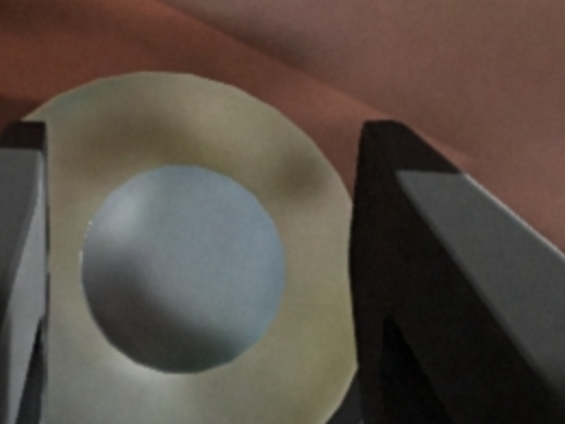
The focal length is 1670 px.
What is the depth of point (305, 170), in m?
0.133
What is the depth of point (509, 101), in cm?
13.0
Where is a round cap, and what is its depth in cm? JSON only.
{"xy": [194, 235], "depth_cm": 12.8}
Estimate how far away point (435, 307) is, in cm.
9.8
